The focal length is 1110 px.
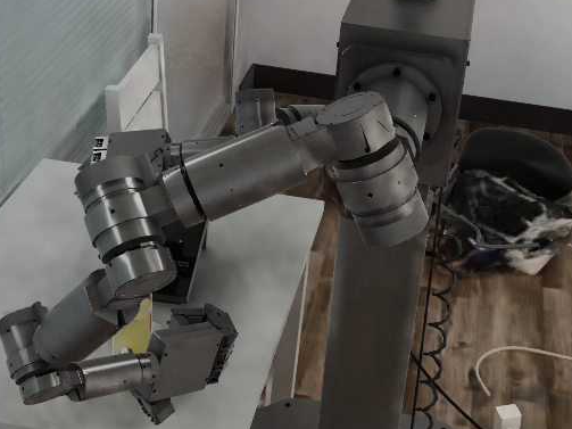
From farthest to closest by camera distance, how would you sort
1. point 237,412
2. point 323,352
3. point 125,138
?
point 323,352 → point 125,138 → point 237,412

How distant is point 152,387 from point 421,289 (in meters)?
2.00

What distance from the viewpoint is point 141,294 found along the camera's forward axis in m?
1.28

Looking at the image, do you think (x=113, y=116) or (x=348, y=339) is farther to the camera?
(x=113, y=116)

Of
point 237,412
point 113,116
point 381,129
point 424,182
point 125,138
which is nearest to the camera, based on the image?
point 381,129

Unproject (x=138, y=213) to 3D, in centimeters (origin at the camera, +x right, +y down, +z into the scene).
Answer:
(-16.3, -0.1, 124.8)

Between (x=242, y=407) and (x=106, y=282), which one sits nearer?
(x=106, y=282)

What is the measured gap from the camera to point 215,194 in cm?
124.4

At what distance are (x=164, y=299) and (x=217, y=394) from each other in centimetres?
26.1

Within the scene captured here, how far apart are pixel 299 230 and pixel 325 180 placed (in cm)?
162.7

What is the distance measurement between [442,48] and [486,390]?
1.73 metres

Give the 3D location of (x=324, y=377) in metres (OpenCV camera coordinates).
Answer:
(0.066, 0.276, 1.885)

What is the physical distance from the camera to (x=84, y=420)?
1702 millimetres

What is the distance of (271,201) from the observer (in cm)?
231.2

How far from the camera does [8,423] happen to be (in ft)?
5.54

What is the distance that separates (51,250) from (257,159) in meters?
0.96

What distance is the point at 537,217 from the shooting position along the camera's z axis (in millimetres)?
3636

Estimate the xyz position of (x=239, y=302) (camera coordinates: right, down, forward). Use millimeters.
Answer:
(-82, 156, 1993)

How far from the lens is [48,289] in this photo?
1.99 m

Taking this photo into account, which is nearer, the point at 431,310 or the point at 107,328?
the point at 107,328

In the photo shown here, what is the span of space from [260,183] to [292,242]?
0.94 meters

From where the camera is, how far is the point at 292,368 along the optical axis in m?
2.48

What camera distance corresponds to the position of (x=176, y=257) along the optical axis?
2001mm
